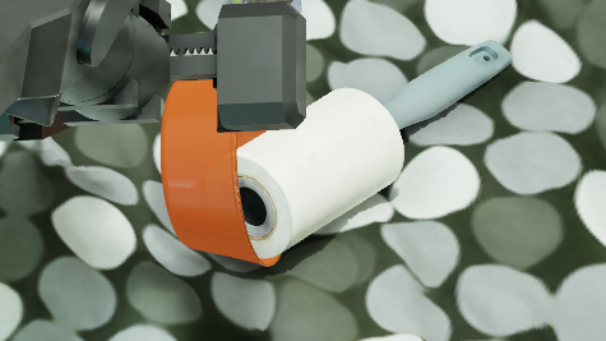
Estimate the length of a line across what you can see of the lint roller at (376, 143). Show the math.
Real span ≈ 5.8 cm
Opposite edges: (341, 88), (398, 176)
Span in pixels = √((398 − 341)² + (176 − 88)²) = 105 px
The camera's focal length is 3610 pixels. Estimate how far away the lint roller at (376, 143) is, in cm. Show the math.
Depth = focal length × real span ÷ span in pixels = 3610 × 5.8 ÷ 105 = 199.4 cm
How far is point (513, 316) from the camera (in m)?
1.948
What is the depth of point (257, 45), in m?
1.789
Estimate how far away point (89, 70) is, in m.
1.709
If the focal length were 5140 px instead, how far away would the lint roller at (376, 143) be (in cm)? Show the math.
Depth = focal length × real span ÷ span in pixels = 5140 × 5.8 ÷ 105 = 283.9 cm
